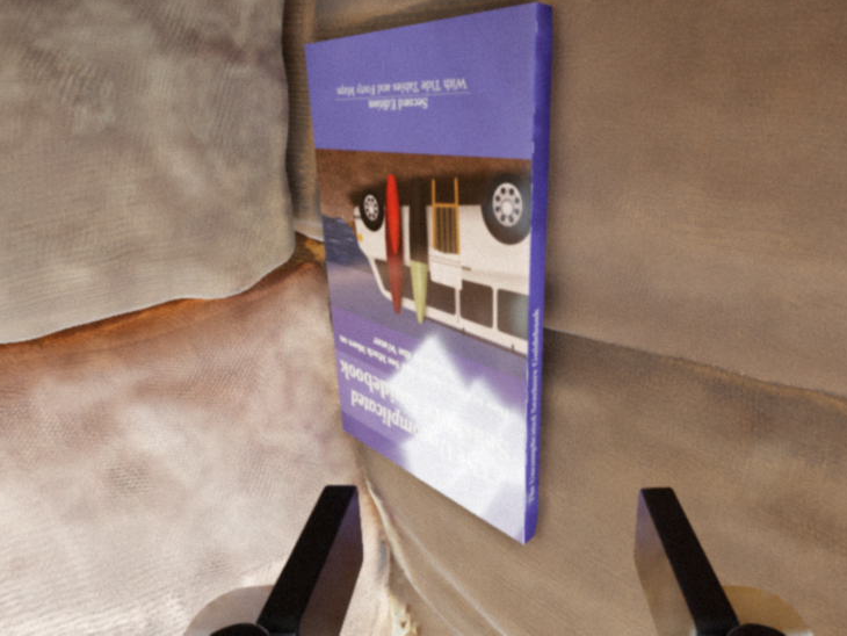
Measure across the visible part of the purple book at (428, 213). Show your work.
Real size: about 22.8 cm
Endpoints: (428, 22), (428, 483)
Size in pixels = 483 - 22 = 461 px
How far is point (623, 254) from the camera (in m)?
0.206
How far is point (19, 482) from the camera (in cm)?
24.9
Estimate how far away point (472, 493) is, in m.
0.269
